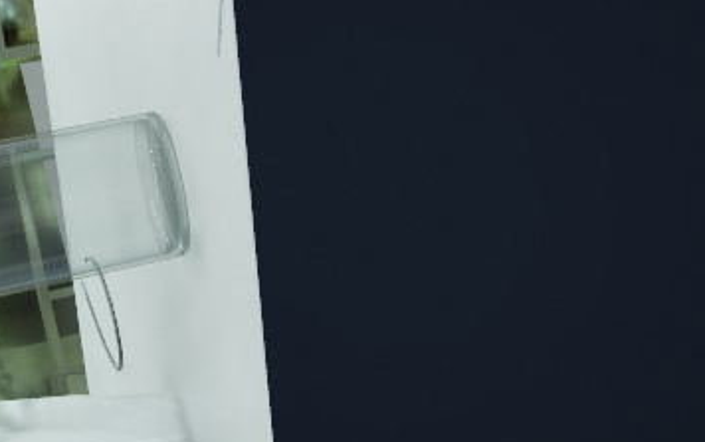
[INFO] range to pixel (490,268): 111mm.
[INFO] deeper object, pixel (658,423) vs pixel (147,12): Pixel (147,12).
[INFO] distance from camera to pixel (303,355): 232mm.
[INFO] pixel (565,326) vs pixel (321,262) closest: Pixel (565,326).
[INFO] d(pixel (658,423), pixel (321,262)): 117mm.
